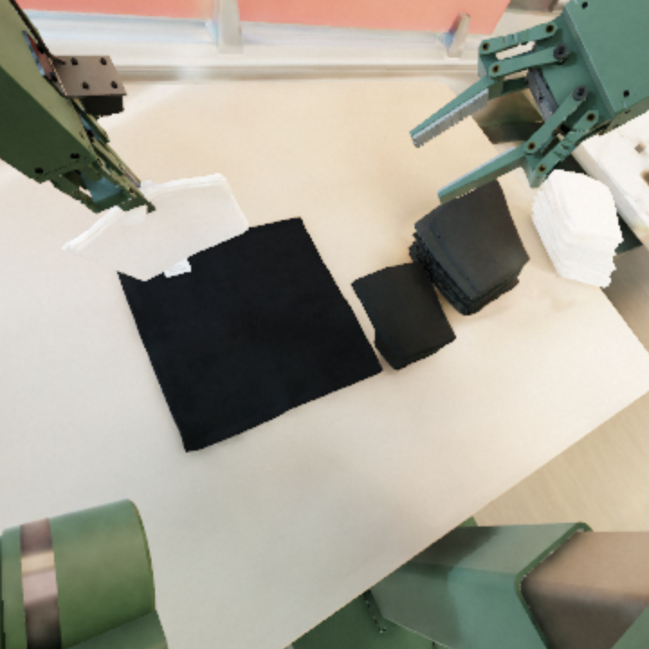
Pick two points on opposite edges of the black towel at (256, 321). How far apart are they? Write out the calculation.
Physical size ≈ 31.0 cm
Endpoints: (151, 363), (338, 289)
Apparent size = √((338 - 151)² + (363 - 289)²) = 201 px
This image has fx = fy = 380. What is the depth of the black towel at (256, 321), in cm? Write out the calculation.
Distance = focal length × physical size / apparent size = 380 × 31.0 / 201 = 58.6 cm
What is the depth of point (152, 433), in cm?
48.5
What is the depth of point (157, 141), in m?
0.67
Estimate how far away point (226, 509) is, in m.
0.47
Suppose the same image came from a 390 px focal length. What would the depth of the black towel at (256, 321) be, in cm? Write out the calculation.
Distance = focal length × physical size / apparent size = 390 × 31.0 / 201 = 60.1 cm
